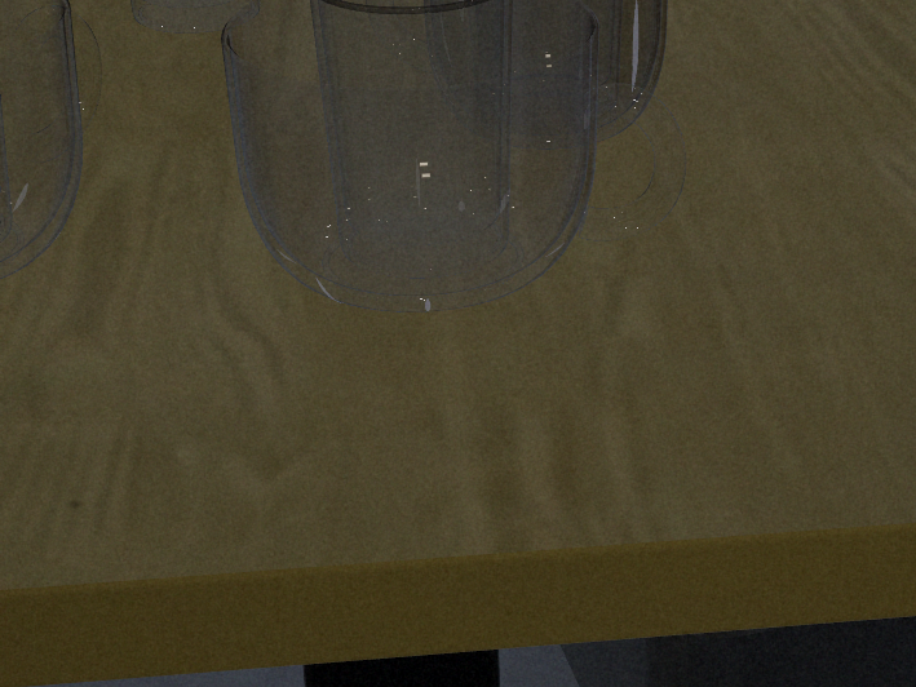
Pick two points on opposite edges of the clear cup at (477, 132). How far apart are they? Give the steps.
True size ≈ 11.4 cm
Edge pixels: (236, 163), (669, 109)
Size in pixels = √((669 - 236)² + (163 - 109)²) = 436 px
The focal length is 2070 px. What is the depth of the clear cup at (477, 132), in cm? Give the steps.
Distance = focal length × true size / size in pixels = 2070 × 11.4 / 436 = 54.1 cm
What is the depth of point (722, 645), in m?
1.314
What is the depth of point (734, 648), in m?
1.316
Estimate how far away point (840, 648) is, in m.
1.343
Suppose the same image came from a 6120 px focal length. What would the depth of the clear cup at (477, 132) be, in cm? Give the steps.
Distance = focal length × true size / size in pixels = 6120 × 11.4 / 436 = 160.0 cm
